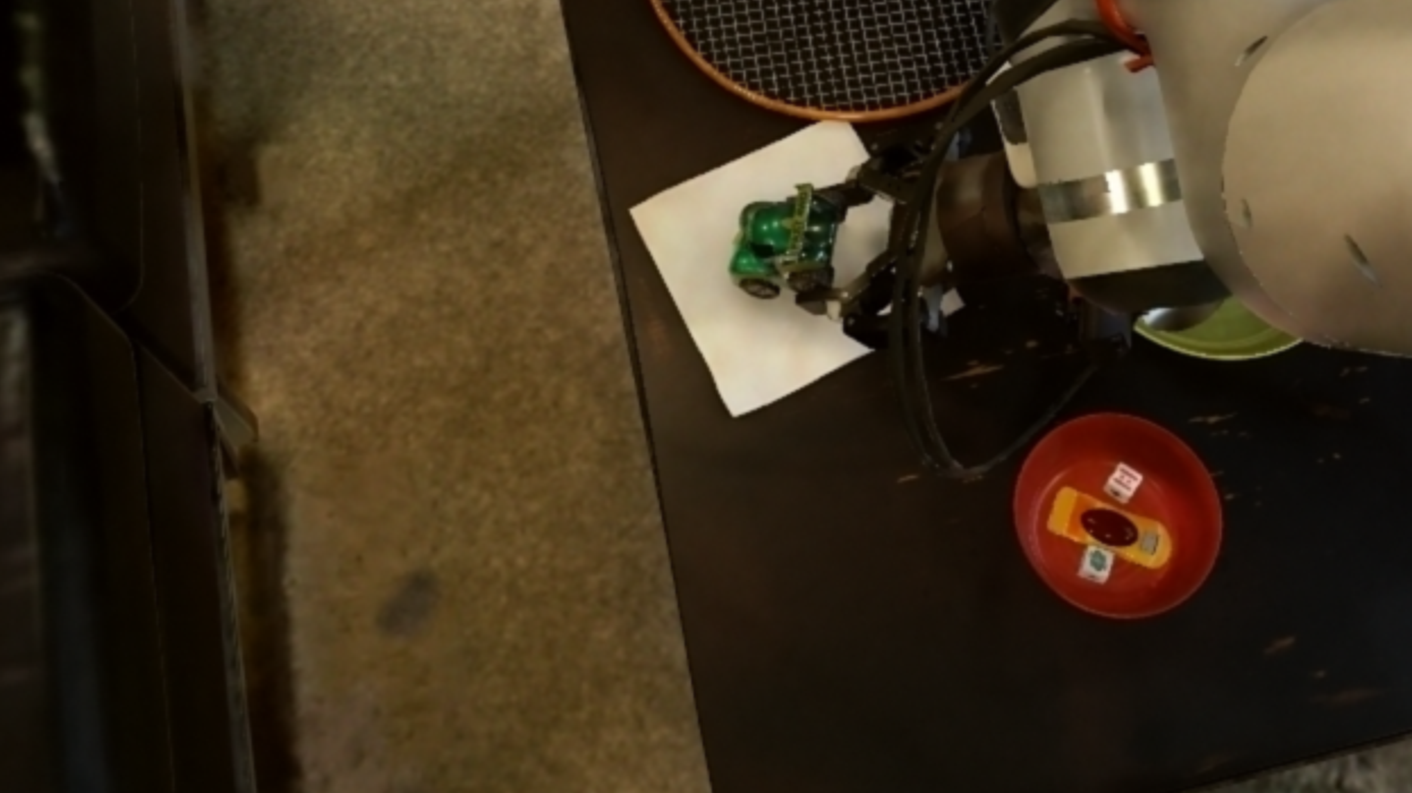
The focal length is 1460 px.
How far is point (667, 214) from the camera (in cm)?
96.5
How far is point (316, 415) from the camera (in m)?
1.328
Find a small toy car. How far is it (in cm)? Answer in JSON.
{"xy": [1089, 526], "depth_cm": 86.1}
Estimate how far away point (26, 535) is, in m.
0.875
